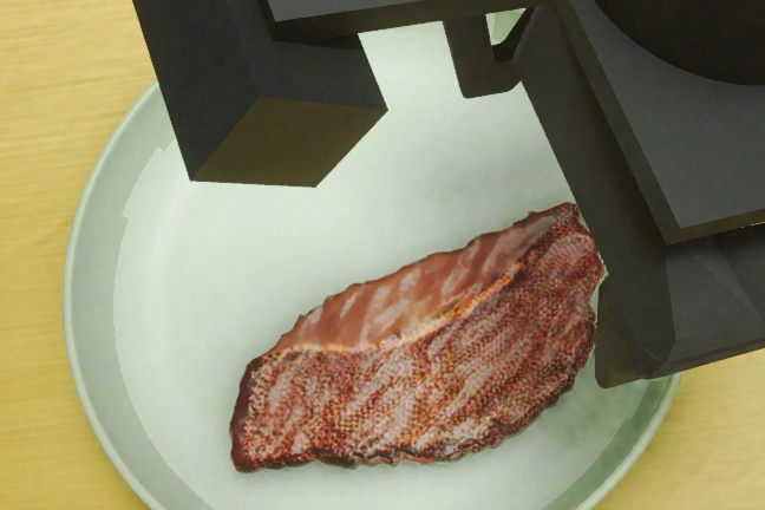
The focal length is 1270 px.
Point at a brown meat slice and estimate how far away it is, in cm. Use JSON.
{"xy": [481, 332], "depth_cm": 41.6}
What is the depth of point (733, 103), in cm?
21.9
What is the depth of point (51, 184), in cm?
46.8
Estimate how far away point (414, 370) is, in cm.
41.5
